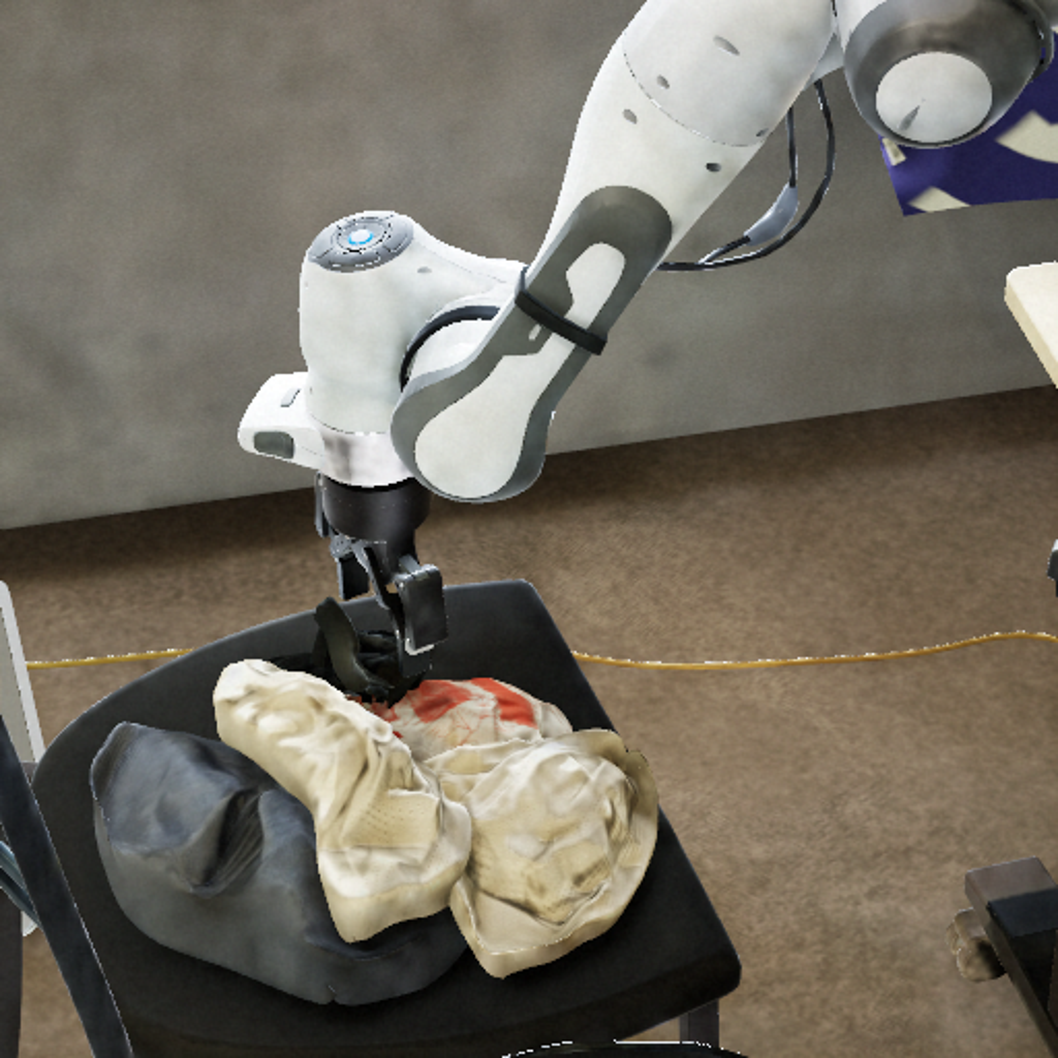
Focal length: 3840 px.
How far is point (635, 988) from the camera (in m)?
2.648
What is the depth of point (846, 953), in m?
3.316
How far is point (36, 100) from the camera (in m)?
3.160
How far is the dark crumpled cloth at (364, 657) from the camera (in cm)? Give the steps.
Actual span ≈ 8.3 cm
Edge pixels: (314, 619), (407, 690)
Span in pixels = sqrt((407 - 314)^2 + (690 - 619)^2) = 117 px
Depth = focal length * actual span / span in pixels = 3840 * 8.3 / 117 = 272.4 cm
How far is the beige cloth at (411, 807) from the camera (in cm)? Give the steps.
Actual span ≈ 27.5 cm
Edge pixels: (268, 774), (648, 864)
Span in pixels = sqrt((648 - 268)^2 + (864 - 774)^2) = 391 px
Depth = focal length * actual span / span in pixels = 3840 * 27.5 / 391 = 270.1 cm
